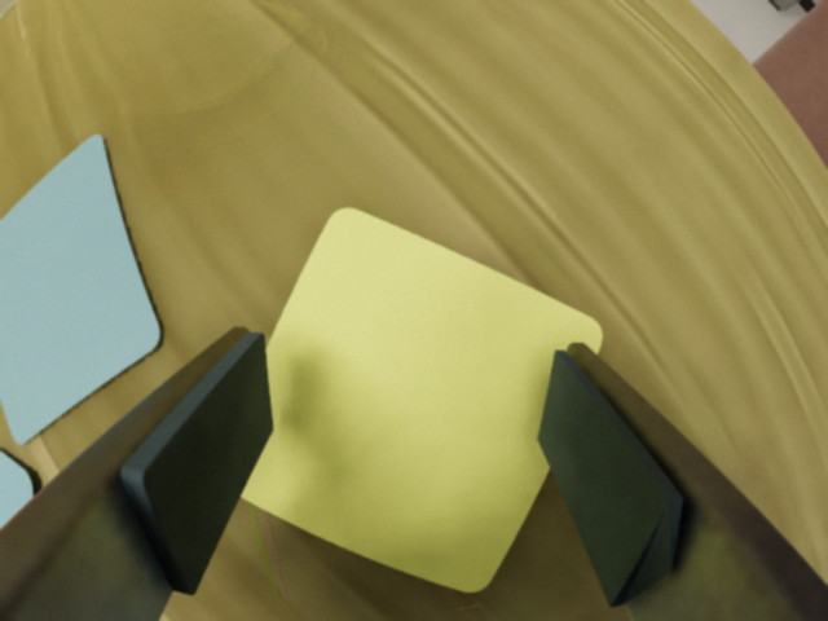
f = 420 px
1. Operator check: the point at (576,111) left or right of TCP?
The point at (576,111) lies to the gripper's right.
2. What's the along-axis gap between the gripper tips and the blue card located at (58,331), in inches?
To be level with the blue card located at (58,331), the gripper must still advance 0.7 in.
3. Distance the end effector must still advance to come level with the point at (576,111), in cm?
Only counting the approach direction, the point at (576,111) is forward of the fingertip plane by 5.0 cm.
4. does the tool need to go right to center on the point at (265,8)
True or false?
False
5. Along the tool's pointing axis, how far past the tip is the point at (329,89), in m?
For the fingertips to be even with the point at (329,89), the arm must advance 0.050 m.
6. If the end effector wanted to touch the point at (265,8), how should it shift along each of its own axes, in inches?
The fingertips will meet the point at (265,8) after a gripper-frame move of 1.9 in left, 4.1 in up and 2.6 in forward.
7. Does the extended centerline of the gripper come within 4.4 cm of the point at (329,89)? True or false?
False
